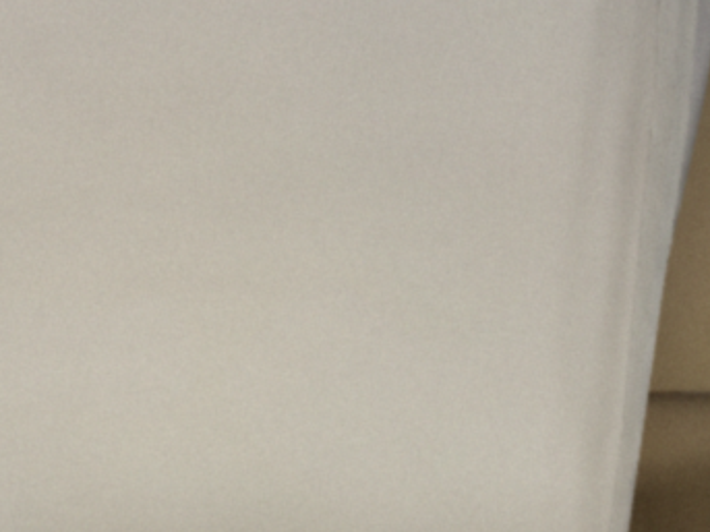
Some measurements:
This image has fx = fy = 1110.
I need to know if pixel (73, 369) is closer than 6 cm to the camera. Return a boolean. False
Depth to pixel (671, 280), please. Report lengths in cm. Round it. Around 18 cm.
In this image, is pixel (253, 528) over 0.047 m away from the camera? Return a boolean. True
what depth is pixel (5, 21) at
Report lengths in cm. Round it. Around 9 cm.
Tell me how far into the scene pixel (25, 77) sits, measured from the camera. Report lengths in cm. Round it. Around 10 cm.
